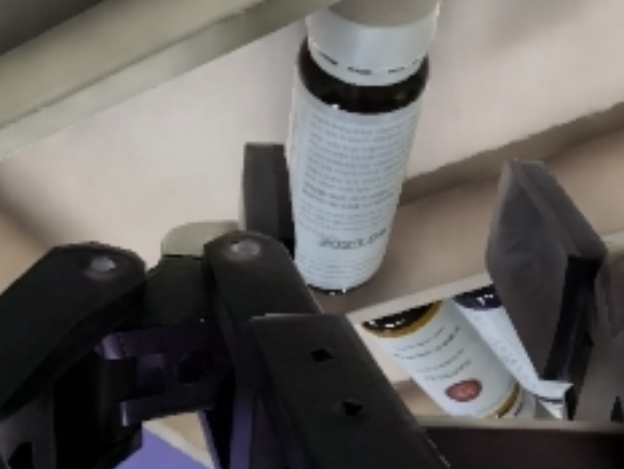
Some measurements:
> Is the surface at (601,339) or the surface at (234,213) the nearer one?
Between the surface at (601,339) and the surface at (234,213), the one that comes first in depth is the surface at (601,339).
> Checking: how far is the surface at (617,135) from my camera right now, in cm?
From where the picture was taken, the surface at (617,135) is about 20.8cm away.
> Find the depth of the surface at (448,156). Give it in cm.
The range from the camera to the surface at (448,156) is 21.3cm.
